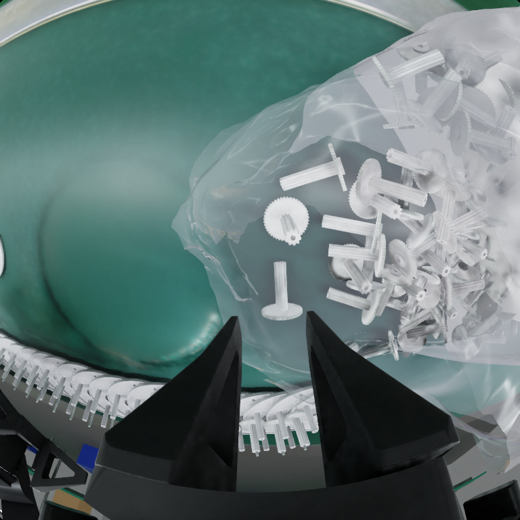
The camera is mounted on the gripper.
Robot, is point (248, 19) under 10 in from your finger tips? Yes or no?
yes
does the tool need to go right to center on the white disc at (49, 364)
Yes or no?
no
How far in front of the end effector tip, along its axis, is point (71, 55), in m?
Around 0.039 m forward.
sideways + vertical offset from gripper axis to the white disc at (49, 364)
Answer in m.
It's 0.196 m to the left and 0.081 m down in the gripper's frame.
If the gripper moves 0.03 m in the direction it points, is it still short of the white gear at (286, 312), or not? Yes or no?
no
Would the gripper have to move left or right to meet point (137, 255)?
left
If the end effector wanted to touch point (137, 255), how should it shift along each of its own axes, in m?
Using the gripper's own axes, the move from the fingertips to point (137, 255) is 0.071 m to the left, 0.019 m up and 0.028 m forward.
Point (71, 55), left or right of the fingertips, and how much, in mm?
Something like 106 mm to the left.
